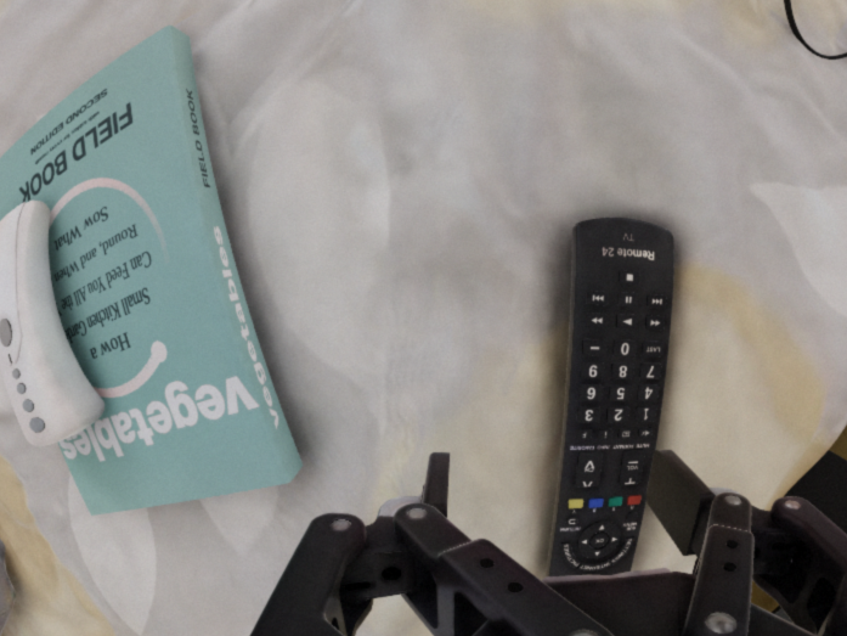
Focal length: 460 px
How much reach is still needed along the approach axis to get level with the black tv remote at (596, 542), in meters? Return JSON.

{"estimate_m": 0.044}

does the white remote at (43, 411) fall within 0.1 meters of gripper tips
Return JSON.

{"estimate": false}

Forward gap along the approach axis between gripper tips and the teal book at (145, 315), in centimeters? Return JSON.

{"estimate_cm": 3.6}

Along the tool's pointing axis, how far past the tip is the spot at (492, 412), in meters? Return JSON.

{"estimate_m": 0.060}

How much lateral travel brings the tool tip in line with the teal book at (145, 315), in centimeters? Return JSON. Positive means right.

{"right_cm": -18.5}

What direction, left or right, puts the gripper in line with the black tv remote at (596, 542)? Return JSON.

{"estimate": "right"}

